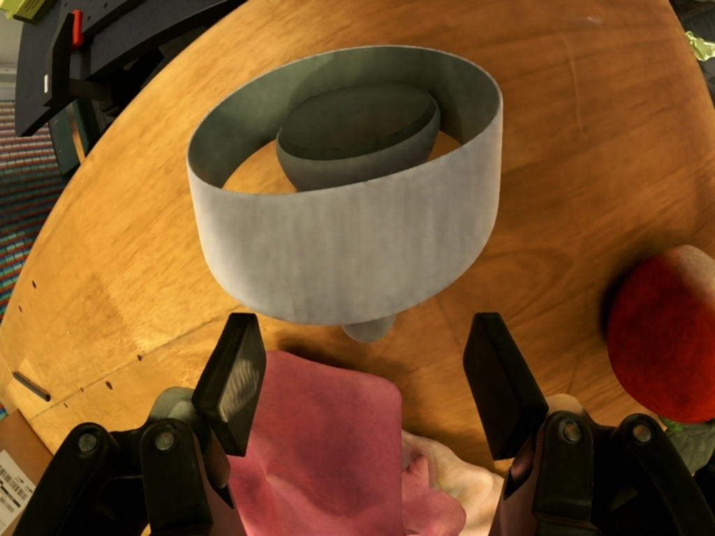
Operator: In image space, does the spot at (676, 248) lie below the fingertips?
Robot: No.
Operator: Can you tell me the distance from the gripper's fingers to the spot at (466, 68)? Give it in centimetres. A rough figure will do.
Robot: About 8 cm straight-line.
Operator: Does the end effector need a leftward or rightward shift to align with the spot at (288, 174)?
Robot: Left, no doubt.
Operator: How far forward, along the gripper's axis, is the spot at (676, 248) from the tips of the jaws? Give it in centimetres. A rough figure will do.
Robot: 2 cm ahead.
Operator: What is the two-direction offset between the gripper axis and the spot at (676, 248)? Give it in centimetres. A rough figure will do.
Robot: The gripper should go 16 cm right and 2 cm up.
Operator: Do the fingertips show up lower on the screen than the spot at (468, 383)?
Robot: No.
